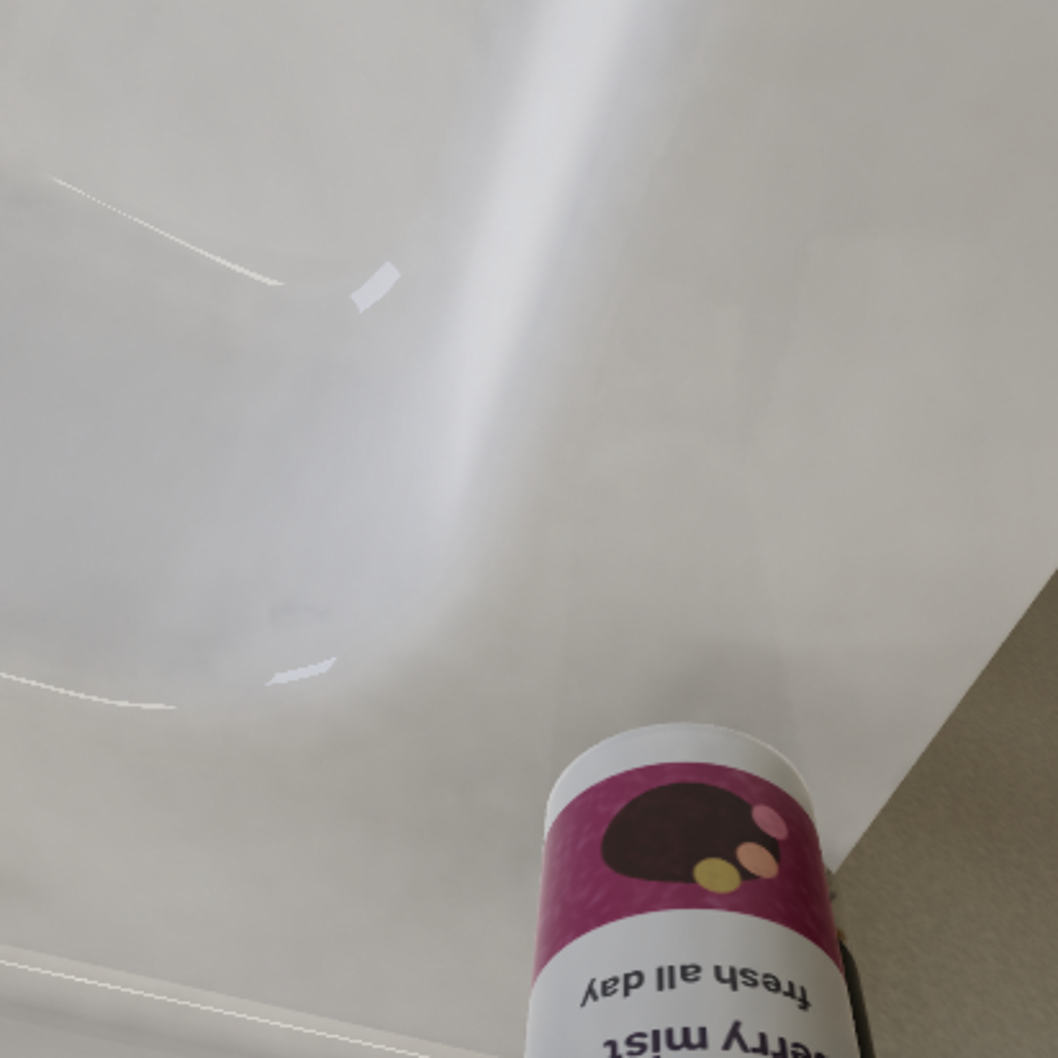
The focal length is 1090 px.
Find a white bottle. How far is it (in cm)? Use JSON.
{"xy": [681, 1028], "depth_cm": 11.1}
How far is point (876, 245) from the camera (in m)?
0.155
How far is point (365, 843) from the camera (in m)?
0.222
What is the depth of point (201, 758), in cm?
21.0
